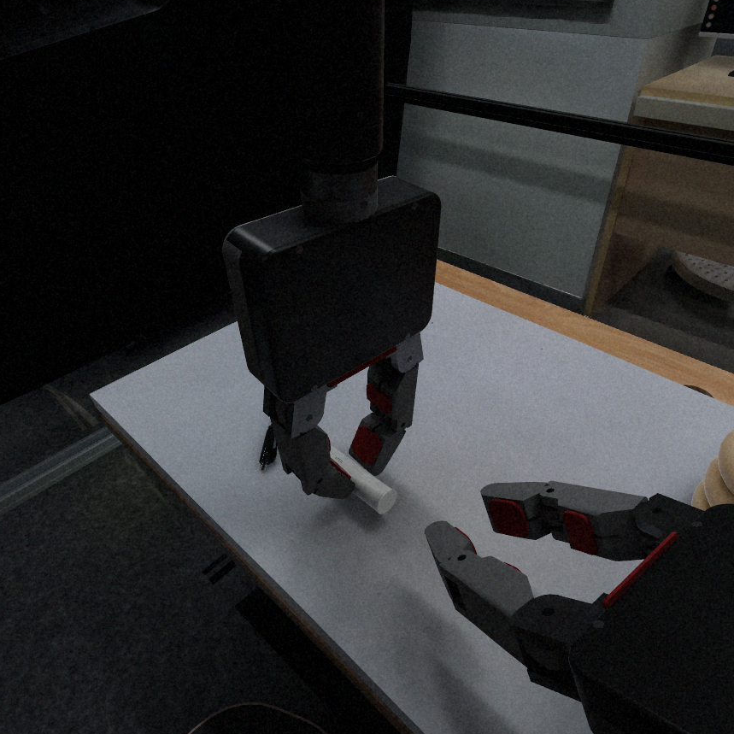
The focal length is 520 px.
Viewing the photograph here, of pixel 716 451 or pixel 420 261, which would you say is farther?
pixel 716 451

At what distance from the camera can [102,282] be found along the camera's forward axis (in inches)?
64.65

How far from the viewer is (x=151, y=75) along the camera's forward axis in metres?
1.490

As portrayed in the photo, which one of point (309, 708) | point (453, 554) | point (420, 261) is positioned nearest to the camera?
point (453, 554)

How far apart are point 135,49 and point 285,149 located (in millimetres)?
575

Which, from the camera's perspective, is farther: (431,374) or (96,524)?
(96,524)

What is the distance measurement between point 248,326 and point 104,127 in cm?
145.3

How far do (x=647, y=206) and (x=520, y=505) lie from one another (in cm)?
149.2

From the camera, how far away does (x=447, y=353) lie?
0.692 metres

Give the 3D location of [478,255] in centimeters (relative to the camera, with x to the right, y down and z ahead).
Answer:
(43.5, -43.0, 202.0)

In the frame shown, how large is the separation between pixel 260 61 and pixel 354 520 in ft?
5.514

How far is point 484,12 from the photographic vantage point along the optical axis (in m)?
1.577

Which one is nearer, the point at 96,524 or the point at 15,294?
the point at 96,524

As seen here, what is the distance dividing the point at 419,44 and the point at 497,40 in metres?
0.306

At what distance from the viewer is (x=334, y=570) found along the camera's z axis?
0.452 m

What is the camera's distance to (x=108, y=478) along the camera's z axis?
1351 mm

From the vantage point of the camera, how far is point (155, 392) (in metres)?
0.655

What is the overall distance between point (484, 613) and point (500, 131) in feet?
5.682

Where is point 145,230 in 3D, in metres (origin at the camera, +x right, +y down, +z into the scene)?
(-0.685, -0.423, 1.673)

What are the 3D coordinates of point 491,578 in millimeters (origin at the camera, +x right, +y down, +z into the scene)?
(74, 124, 299)

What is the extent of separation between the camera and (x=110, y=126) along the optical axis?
1.485 metres

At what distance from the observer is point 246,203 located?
6.213 ft

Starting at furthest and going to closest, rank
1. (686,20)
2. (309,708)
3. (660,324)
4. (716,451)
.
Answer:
(660,324), (686,20), (309,708), (716,451)
